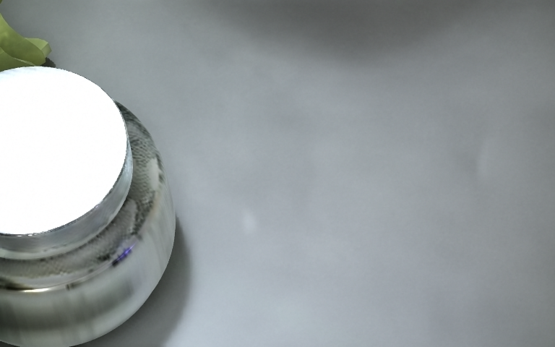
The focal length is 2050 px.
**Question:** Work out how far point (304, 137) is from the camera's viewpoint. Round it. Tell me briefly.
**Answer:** Depth: 0.69 m.

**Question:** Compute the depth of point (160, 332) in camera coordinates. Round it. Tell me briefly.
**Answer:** Maybe 0.65 m.

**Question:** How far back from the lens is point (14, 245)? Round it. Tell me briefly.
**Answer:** 0.61 m.

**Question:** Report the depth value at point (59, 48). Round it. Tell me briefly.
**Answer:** Maybe 0.72 m.

